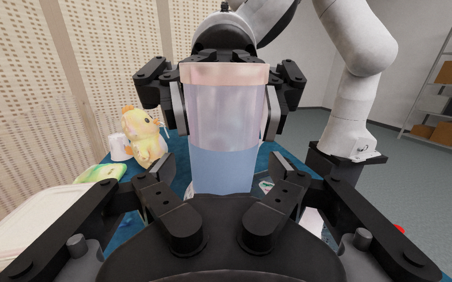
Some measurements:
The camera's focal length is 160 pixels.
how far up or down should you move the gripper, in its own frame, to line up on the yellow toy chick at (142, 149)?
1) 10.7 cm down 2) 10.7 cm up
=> 1
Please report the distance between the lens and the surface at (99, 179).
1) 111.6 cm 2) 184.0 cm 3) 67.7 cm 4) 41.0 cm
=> 4
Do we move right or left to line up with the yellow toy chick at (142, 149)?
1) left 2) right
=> 1
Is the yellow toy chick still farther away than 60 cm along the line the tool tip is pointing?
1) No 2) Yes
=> 1
